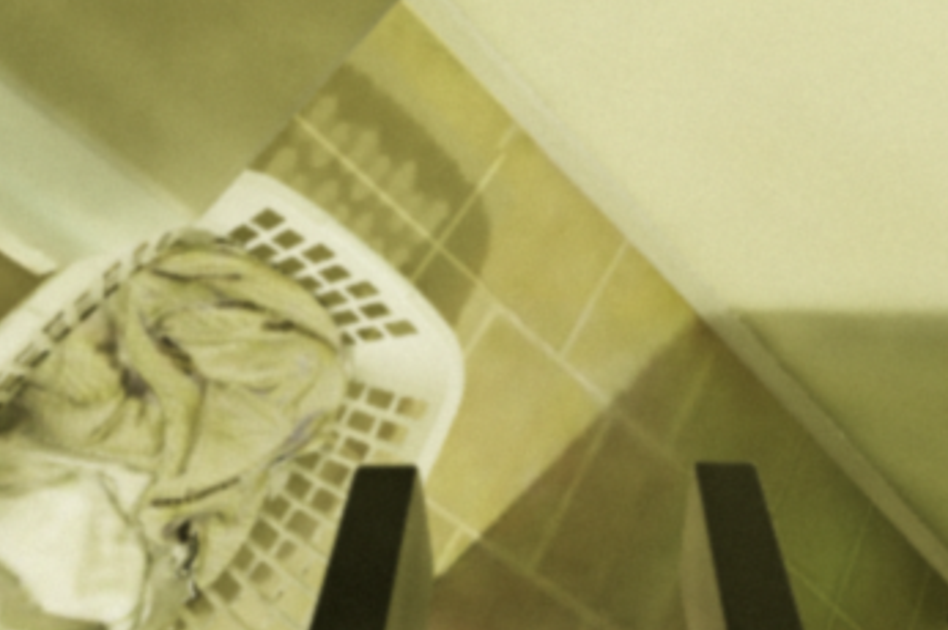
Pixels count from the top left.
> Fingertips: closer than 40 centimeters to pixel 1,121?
yep
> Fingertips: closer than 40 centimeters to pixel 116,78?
yep
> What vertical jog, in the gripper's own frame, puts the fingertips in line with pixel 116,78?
up by 1.5 centimeters
